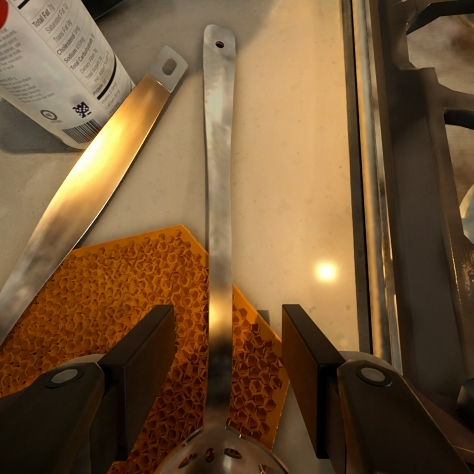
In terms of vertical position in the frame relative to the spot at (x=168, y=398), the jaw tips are further up.
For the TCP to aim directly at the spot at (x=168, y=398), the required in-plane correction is 3 cm to the left and 5 cm down.
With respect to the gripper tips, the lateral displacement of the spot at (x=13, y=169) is 18 cm to the left.
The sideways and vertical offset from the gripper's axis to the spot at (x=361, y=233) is 8 cm to the right and 4 cm up.
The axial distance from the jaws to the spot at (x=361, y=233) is 4 cm.
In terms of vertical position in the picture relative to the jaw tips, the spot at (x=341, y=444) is further down.
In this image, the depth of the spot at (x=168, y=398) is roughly 11 cm.
